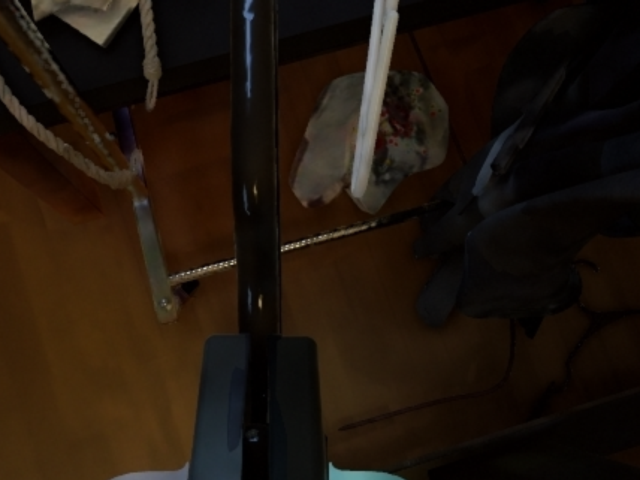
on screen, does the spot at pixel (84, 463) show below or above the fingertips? below
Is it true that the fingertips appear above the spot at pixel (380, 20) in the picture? no
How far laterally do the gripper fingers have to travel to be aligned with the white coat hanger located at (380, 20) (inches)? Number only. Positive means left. -2.8
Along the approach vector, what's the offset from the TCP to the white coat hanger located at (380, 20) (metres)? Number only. 0.388
